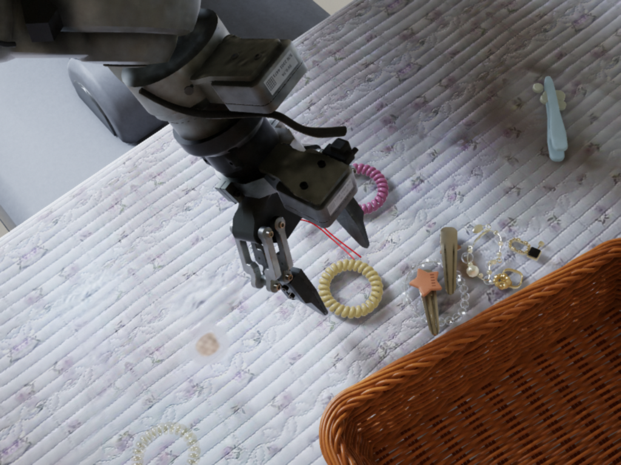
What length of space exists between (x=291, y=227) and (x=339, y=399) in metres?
0.130

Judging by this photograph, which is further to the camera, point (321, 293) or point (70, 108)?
point (70, 108)

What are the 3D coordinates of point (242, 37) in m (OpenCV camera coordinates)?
(-0.101, -0.289, 1.214)

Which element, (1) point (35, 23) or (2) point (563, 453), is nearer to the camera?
(1) point (35, 23)

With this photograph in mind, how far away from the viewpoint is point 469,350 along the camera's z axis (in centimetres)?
61.6

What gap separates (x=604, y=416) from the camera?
2.026 feet

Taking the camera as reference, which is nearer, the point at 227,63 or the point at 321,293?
the point at 227,63

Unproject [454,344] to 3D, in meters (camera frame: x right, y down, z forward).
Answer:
(0.106, 0.082, 0.602)

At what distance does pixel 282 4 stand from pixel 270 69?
81.5 cm

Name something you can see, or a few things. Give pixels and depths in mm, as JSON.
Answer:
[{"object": "clear bracelet", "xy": [413, 269], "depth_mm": 696}, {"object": "cream coil hair tie", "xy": [360, 266], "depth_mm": 696}, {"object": "light blue hair clip", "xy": [555, 119], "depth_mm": 748}, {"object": "orange wicker basket", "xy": [367, 400], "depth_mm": 596}, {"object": "metallic hair clip", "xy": [446, 238], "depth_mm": 699}, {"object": "purple coil hair tie", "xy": [380, 184], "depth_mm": 734}]

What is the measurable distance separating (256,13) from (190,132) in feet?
2.440

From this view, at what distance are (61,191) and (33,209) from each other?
45 millimetres

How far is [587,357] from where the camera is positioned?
2.112 ft

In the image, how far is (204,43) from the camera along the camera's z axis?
0.505 meters

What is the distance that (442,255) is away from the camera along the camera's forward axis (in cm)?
69.3

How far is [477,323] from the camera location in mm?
608

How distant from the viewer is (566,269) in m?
0.623

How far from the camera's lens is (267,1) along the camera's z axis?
1250 millimetres
